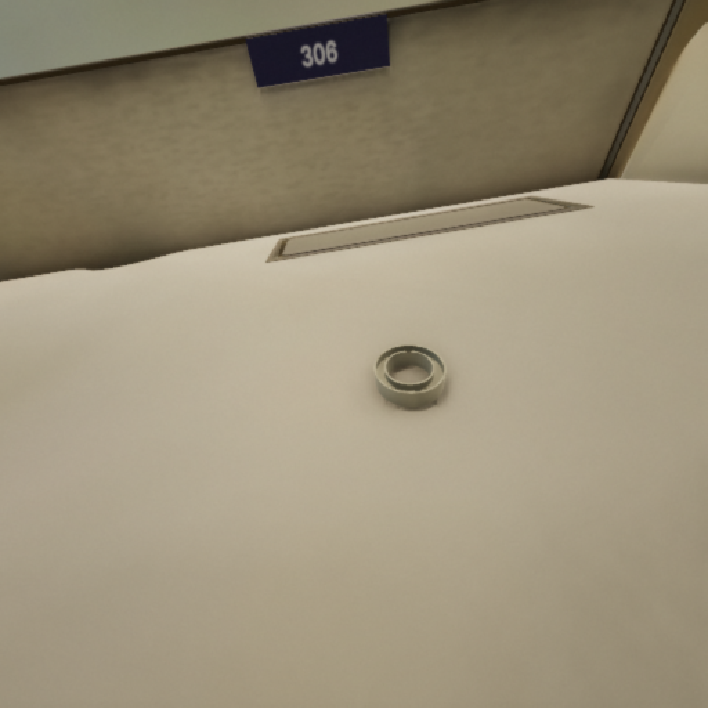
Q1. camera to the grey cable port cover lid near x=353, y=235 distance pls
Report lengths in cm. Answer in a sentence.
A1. That's 40.7 cm.

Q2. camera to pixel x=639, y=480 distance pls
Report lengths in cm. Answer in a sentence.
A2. That's 8.7 cm.

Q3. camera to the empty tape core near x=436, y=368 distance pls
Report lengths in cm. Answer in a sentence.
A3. That's 13.4 cm.

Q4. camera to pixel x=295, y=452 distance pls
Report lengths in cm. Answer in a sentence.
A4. That's 11.3 cm.

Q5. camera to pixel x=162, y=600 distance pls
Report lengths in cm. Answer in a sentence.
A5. That's 7.9 cm.

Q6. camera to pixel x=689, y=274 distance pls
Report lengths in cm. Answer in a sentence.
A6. That's 18.4 cm.

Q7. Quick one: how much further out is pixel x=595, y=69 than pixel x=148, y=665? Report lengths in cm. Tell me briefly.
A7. Approximately 34.2 cm.

